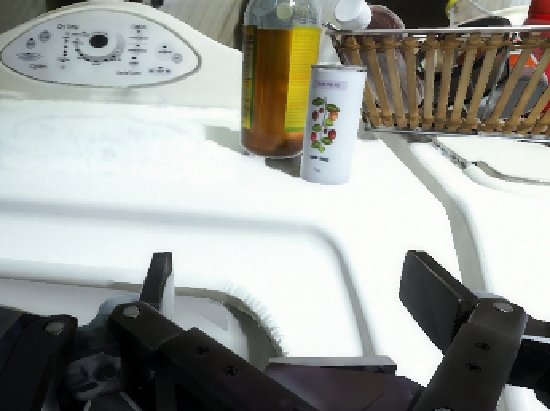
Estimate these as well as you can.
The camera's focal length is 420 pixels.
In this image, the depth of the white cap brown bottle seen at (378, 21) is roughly 17.1 in.
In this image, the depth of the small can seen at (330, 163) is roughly 12.9 in.
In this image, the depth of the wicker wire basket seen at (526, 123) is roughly 17.6 in.
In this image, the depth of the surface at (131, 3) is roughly 28.0 in.
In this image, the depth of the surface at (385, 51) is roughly 17.1 in.
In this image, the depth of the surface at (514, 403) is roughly 8.7 in.
